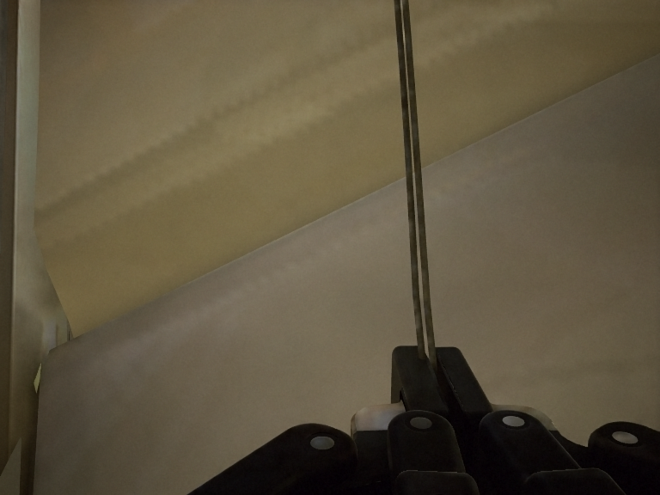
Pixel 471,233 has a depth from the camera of 310 millimetres.
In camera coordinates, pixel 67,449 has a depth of 360 millimetres.
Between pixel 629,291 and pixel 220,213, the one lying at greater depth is pixel 220,213.
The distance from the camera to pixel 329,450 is 115 millimetres.
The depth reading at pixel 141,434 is 343 millimetres.
